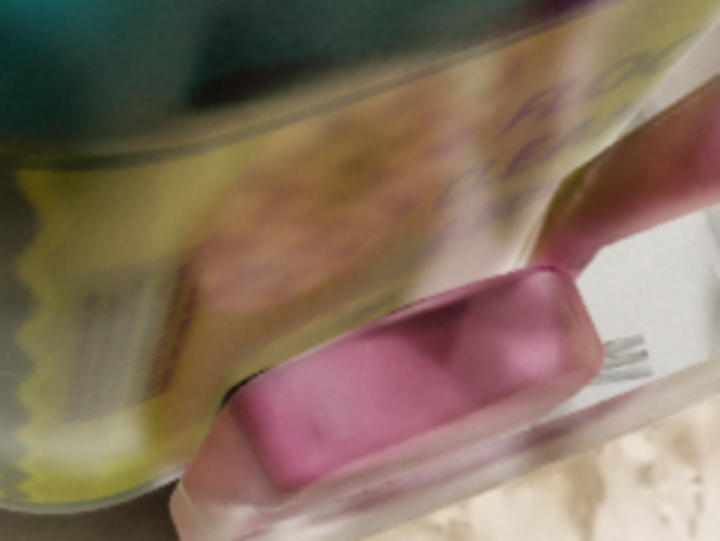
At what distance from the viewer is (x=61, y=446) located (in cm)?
23.9

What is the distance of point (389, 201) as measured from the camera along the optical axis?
19.9 cm

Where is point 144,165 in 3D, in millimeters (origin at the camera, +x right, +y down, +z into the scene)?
(-23, -11, 141)

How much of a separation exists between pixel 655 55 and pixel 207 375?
0.10 metres

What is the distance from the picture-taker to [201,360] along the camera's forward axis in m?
0.22

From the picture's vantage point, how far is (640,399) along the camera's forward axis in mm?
264

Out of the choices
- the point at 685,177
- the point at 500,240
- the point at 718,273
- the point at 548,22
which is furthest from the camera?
the point at 718,273

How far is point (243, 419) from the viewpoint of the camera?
0.730 feet

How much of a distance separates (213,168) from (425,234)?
8.6 centimetres

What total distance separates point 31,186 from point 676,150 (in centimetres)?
9.1

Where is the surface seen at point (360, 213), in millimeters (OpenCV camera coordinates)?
(0, -9, 195)

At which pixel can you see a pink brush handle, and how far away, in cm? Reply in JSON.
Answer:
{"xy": [664, 168], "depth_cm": 18.5}

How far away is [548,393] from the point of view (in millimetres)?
242

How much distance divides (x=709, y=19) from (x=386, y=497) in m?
0.11

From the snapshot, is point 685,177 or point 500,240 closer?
point 685,177

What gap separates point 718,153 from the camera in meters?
0.17

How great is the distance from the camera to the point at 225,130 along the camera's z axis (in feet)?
0.46

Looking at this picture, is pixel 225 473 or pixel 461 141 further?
pixel 225 473
